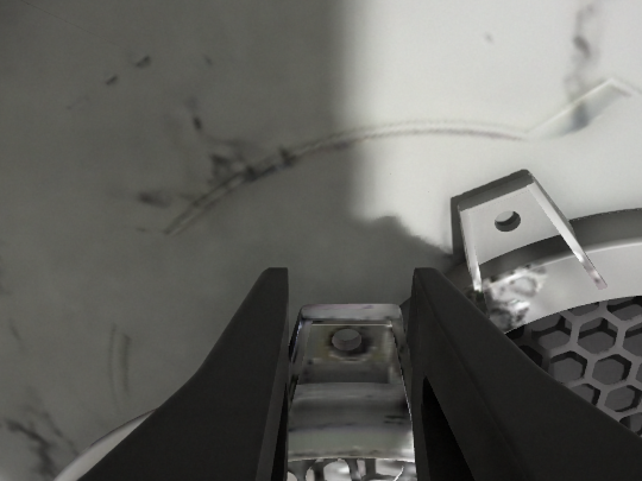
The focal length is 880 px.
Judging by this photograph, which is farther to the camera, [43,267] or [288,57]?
[43,267]

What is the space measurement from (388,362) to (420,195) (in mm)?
36

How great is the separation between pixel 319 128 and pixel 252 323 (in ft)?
0.166

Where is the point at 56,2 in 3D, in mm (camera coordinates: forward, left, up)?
(124, 38, 34)

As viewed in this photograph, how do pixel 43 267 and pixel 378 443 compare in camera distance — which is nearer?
pixel 378 443

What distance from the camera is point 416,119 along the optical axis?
5.41 inches

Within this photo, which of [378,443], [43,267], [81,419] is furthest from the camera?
[81,419]

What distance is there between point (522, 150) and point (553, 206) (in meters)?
0.011

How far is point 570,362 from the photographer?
6.58 inches

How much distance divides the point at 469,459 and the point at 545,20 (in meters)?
0.071

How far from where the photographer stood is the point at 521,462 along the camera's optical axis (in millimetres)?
68

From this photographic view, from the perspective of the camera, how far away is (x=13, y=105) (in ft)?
0.436

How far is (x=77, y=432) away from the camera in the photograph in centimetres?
17.8

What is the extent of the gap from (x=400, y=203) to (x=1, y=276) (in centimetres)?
7.1

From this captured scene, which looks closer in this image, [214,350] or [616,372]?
[214,350]

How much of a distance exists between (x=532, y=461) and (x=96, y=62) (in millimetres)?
90

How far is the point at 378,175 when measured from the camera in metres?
0.143

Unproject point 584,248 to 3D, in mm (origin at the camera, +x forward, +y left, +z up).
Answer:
(146, -43, -1)

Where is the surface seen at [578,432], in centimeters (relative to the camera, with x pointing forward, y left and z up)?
(7.3, -2.1, -1.6)

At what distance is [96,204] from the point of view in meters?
0.145

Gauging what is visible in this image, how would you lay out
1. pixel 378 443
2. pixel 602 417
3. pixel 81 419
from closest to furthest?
pixel 602 417, pixel 378 443, pixel 81 419

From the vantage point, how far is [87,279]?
0.506 feet

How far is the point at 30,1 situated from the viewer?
4.86 inches
